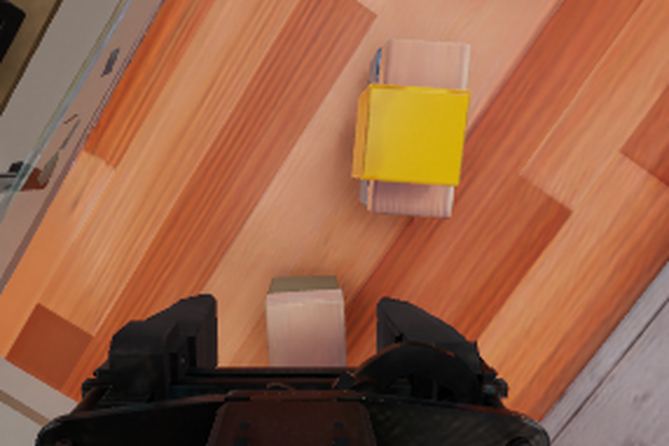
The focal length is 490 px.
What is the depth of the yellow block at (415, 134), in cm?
14.7
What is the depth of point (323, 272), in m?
0.225
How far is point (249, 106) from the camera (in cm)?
21.4
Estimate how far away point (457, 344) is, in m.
0.112
